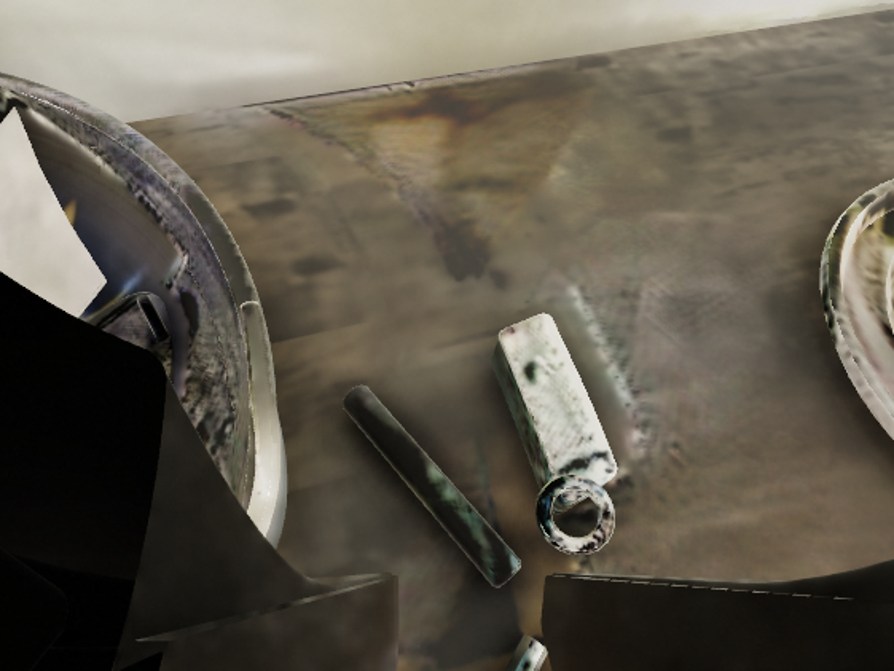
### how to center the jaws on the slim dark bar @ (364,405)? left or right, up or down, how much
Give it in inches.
left 1.0, then up 0.0

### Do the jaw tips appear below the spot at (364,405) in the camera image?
yes

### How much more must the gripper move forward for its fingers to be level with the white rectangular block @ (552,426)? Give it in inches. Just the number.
2.5

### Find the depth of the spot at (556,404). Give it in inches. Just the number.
6.4

